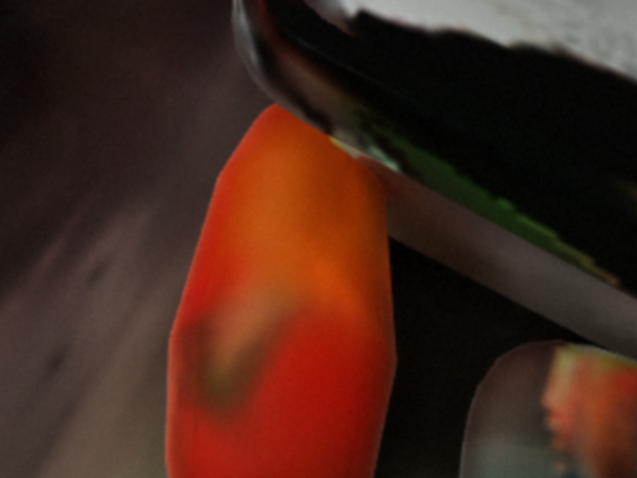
How far does the point at (x=292, y=93) sit from the red-orange toy seen at (x=248, y=427), in inches? Round it.
Answer: 2 inches
how far apart the point at (x=386, y=110) and the point at (x=135, y=18)
A) 33 inches B) 8 inches C) 17 inches D) 4 inches
Answer: D
Checking: how far is the point at (x=386, y=110) from my camera right now, in inches? Round it.
Answer: 3 inches
From the camera, how far is the red-orange toy seen at (x=248, y=427)?
A) 7 inches B) 4 inches
Answer: B
I need to know which is nearer the camera, the point at (x=292, y=411) or the point at (x=607, y=200).
A) the point at (x=607, y=200) B) the point at (x=292, y=411)
Answer: A
Is the distance from the camera to the point at (x=296, y=91) smaller than the distance from the camera to the point at (x=135, y=18)?
A) No B) Yes
Answer: B
In terms of distance from the camera, does the point at (x=292, y=93) exceed the point at (x=64, y=402)?
A) Yes B) No
Answer: B
